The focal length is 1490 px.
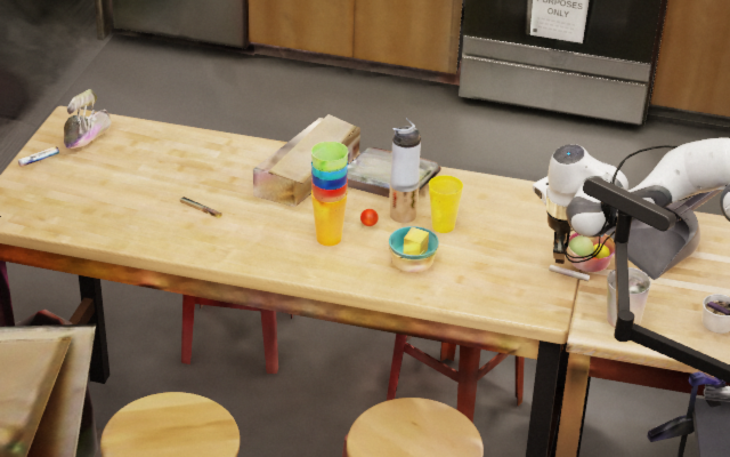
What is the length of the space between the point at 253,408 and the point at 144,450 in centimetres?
112.8

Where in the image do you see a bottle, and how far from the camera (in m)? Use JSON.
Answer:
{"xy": [406, 214], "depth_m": 3.753}

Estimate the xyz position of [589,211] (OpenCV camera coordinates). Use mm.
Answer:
(486, -36, 3229)

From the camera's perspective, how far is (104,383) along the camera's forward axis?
4.71 m

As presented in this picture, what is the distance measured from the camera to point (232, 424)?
3616 millimetres

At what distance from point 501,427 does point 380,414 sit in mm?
1040

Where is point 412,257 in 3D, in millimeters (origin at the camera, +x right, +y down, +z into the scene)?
(113, 70, 3563)

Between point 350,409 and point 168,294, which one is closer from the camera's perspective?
point 350,409

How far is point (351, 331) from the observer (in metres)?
4.96

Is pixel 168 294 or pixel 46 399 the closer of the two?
pixel 46 399

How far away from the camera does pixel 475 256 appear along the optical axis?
12.030 ft

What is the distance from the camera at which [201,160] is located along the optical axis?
3985 millimetres

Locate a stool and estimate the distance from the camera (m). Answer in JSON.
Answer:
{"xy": [469, 378], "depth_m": 4.375}

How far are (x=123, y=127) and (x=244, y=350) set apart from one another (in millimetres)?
1053

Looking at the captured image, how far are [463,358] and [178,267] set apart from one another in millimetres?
1076

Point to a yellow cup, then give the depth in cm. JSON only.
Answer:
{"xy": [443, 208], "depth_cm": 368.4}

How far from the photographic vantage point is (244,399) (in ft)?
15.35

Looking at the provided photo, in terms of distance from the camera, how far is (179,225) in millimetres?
3742

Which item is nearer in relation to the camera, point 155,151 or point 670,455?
point 155,151

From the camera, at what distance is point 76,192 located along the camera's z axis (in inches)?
151.56
